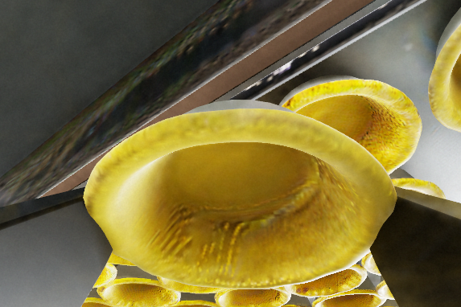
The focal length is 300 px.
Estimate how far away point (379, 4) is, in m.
0.098
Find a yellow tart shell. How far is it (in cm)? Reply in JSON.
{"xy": [195, 213], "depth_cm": 8.6}
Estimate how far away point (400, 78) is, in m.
0.118
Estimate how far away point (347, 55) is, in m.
0.111
